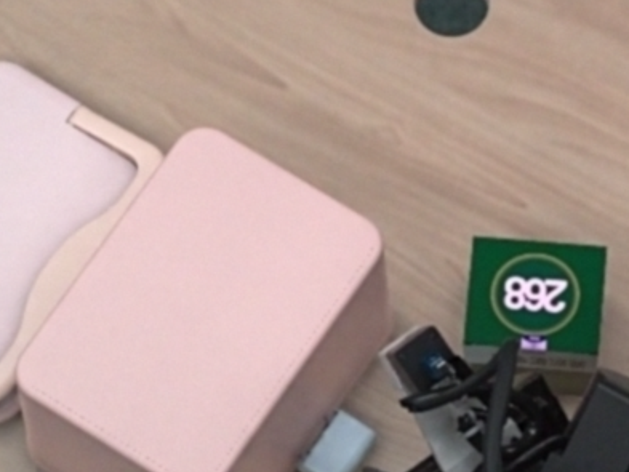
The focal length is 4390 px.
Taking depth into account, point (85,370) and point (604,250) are 0.33 m apart.
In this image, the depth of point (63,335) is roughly 2.64 m.
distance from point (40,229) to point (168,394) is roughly 0.20 m
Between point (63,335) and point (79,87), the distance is 0.26 m.
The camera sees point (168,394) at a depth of 2.62 m.
